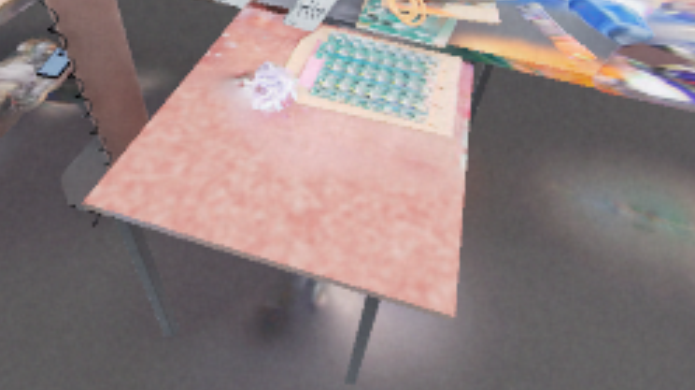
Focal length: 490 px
Prompt: Which has the larger distance to the camera, the spot at pixel (x=71, y=200) or the flat beige sheet located at (x=438, y=110)?
Response: the spot at pixel (x=71, y=200)

Prompt: is the green circuit boards located at (x=348, y=82) further away than 1 metre from cam
Yes or no?
Response: yes

Prompt: Can you tell how far the spot at pixel (x=441, y=124) is from the camera?
Response: 1.28 metres

Prompt: the depth at the spot at pixel (x=371, y=40)?
Response: 1.48 metres

Prompt: Estimate how far from the lens the spot at pixel (x=105, y=79) is.
Response: 1.54 metres

